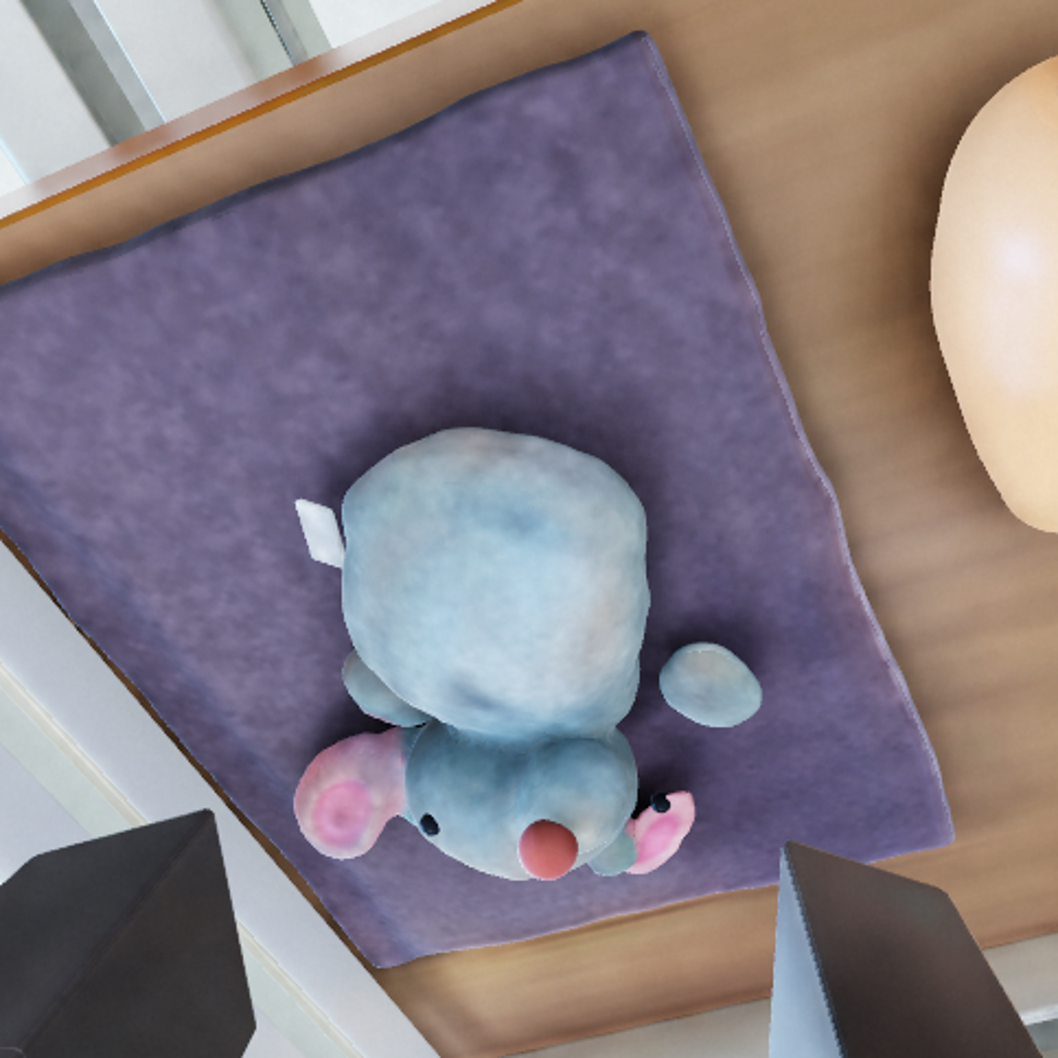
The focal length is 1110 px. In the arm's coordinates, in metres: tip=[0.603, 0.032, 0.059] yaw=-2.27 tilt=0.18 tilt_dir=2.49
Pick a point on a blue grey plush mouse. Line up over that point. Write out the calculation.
Blue grey plush mouse: at (513, 688)
Where the gripper would land: (533, 661)
Gap right in the picture ≈ -0.002 m
Gap up in the picture ≈ -0.003 m
Picture right, in the arm's axes = (cos(yaw), sin(yaw)) = (cos(-2.27), sin(-2.27)) = (-0.644, -0.765)
Picture up, in the arm's axes = (-sin(yaw), cos(yaw)) = (0.765, -0.644)
Move = gap right * picture right + gap up * picture up = -0.002 * (-0.644, -0.765) + (-0.003) * (0.765, -0.644) = (-0.001, 0.003) m
Target = tip + move = (0.603, 0.032) + (-0.001, 0.003) = (0.602, 0.035) m
Length of the move = sqrt((-0.001)^2 + 0.003^2) = 0.003 m
Lined up before moving (within 0.02 m)? 0.003 < 0.02, so yes
